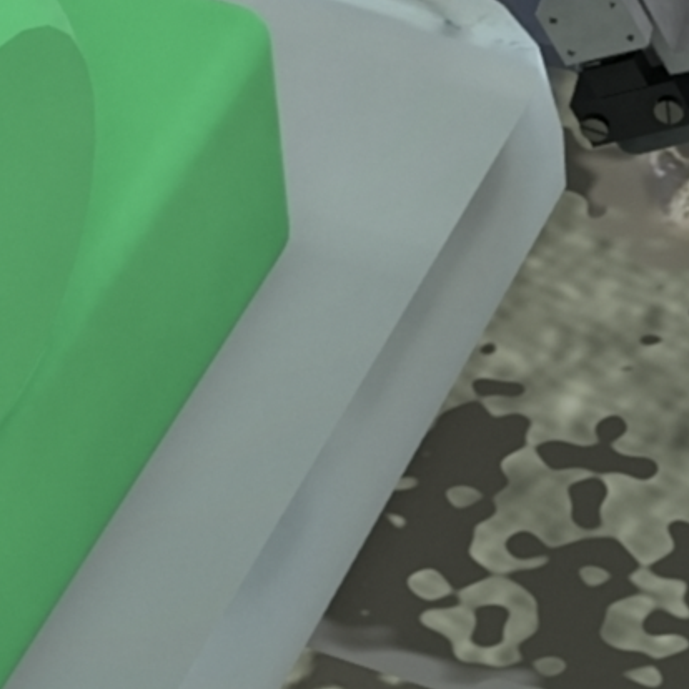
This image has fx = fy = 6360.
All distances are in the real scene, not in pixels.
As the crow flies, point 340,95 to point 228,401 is 0.1 meters.
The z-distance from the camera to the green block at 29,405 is 1.3 meters.
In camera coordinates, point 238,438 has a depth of 1.3 meters.
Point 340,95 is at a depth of 1.4 meters.
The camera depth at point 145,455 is 1.3 meters.
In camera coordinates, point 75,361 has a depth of 1.3 meters.
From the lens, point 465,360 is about 1.4 meters away.
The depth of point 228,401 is 1.4 meters.
